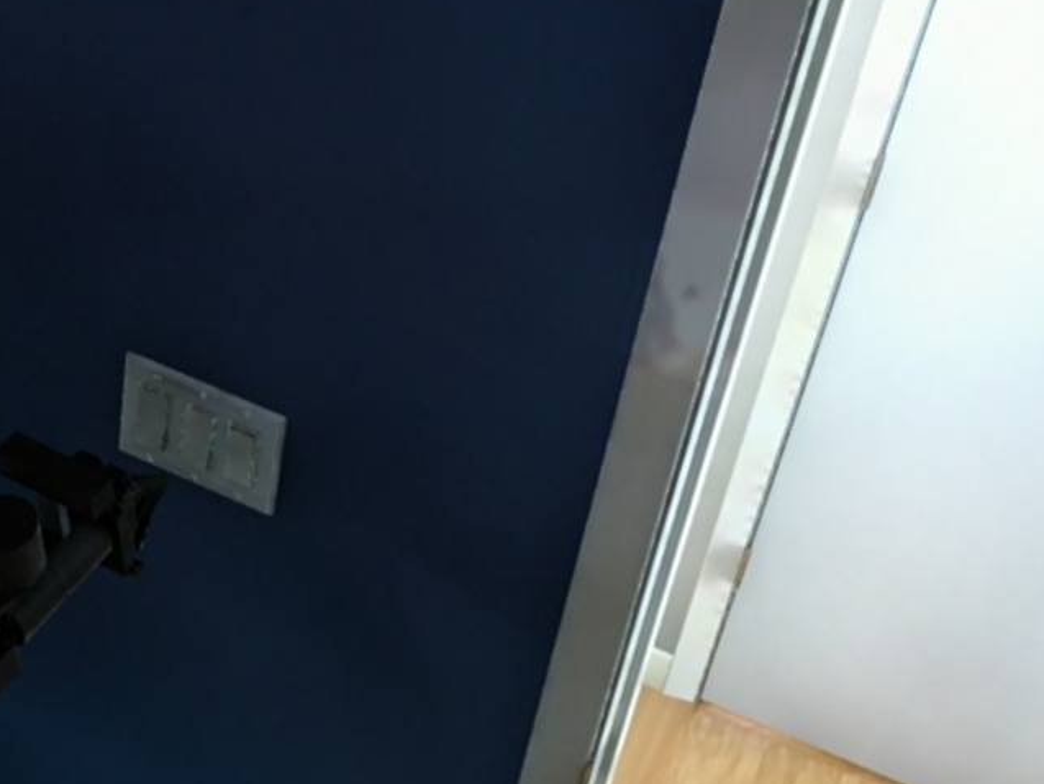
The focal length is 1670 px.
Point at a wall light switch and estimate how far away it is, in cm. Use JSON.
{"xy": [264, 491], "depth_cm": 151.8}
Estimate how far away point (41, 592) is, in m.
1.271
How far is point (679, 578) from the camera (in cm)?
286.0
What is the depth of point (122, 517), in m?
1.312
